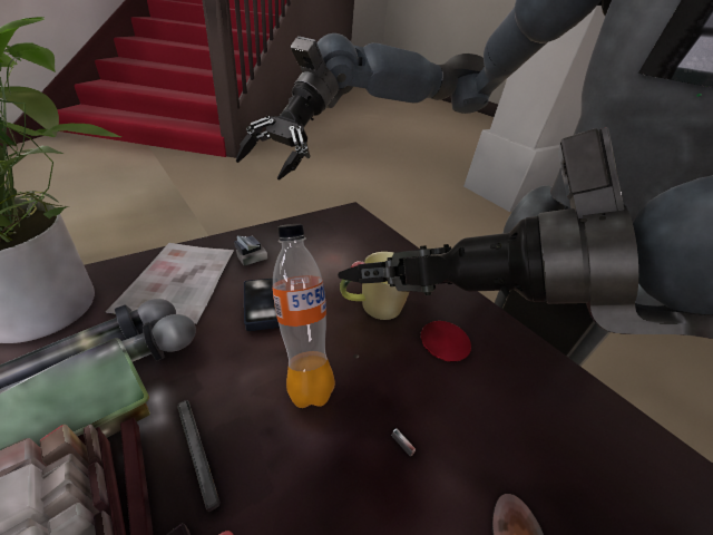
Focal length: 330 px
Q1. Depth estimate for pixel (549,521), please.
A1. 15.3 inches.

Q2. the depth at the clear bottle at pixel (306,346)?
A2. 16.3 inches.

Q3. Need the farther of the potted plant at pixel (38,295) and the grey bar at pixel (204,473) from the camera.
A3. The potted plant.

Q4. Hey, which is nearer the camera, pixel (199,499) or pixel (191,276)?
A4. Pixel (199,499).

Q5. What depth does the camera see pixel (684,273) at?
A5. 8.0 inches.

